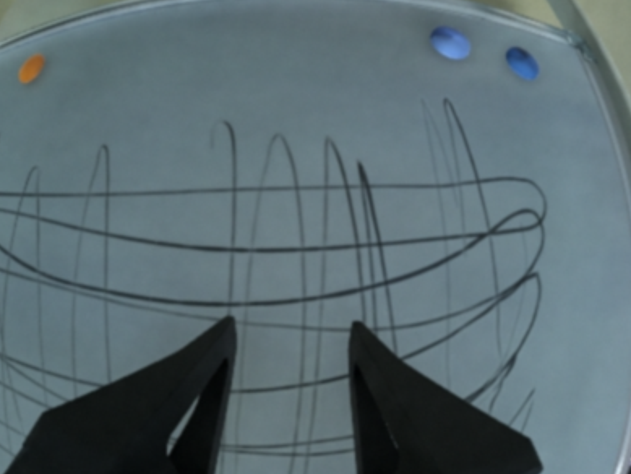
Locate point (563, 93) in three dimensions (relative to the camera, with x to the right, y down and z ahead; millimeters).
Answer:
(186, -100, 174)

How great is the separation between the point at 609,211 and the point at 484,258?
0.385 ft

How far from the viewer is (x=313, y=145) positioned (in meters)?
0.158

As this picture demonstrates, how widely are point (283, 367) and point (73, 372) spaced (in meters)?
0.116

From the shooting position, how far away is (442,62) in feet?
0.566

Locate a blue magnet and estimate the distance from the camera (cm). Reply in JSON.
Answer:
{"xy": [442, 41], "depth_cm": 16.8}

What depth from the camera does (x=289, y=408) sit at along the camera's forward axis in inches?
5.26

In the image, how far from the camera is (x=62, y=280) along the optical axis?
0.140 metres

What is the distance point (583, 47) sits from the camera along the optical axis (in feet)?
0.594

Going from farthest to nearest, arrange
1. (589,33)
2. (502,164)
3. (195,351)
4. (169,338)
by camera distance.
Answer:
(589,33) → (502,164) → (169,338) → (195,351)

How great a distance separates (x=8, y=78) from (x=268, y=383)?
1.052ft

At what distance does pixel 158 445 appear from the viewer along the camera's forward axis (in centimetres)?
4.8

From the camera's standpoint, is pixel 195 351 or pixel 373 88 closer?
pixel 195 351

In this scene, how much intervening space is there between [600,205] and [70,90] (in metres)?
0.372

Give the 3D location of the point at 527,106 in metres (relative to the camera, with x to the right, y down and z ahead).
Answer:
(0.141, -0.082, 0.169)

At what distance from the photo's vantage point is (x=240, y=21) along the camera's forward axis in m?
0.175

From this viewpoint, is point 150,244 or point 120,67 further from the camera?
point 120,67

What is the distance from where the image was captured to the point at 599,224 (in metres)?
0.155
